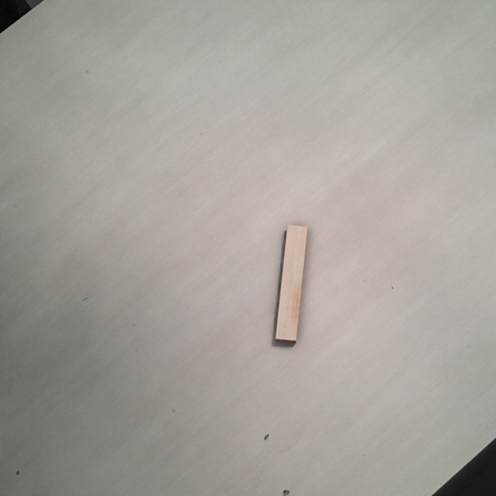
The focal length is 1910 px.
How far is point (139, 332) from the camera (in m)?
1.637
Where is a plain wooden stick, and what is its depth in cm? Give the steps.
Position in the image: (293, 268)
Edge pixels: (281, 283), (301, 285)
Apparent size = √((301 − 281)² + (285 − 283)²) = 20 px
Real size ≈ 1.7 cm
Distance from the camera = focal length × real size ÷ apparent size = 1910 × 1.7 ÷ 20 = 162.3 cm
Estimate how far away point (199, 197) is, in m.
1.685
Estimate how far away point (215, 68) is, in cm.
173.5
